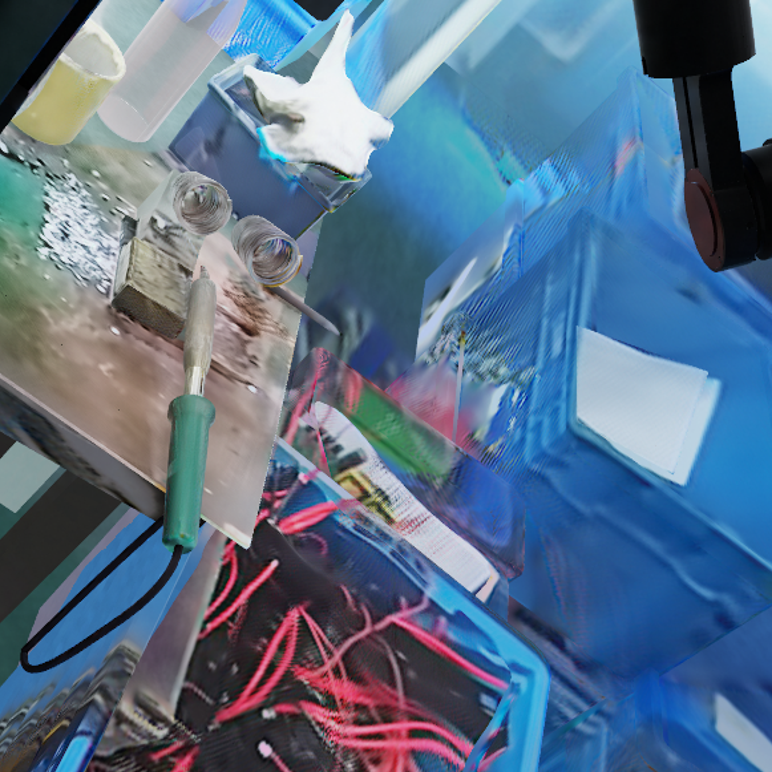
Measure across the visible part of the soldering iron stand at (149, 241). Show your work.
Real size: about 6.1 cm
Endpoints: (119, 229), (196, 260)
Apparent size = sqrt((196 - 119)^2 + (260 - 229)^2) = 83 px
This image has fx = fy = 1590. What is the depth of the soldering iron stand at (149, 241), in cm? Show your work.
Distance = focal length * real size / apparent size = 1590 * 6.1 / 83 = 116.9 cm
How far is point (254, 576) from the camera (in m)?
1.349
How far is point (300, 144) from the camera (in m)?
1.228
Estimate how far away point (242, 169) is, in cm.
127.1
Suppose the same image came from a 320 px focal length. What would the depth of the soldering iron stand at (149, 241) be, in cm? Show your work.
Distance = focal length * real size / apparent size = 320 * 6.1 / 83 = 23.5 cm
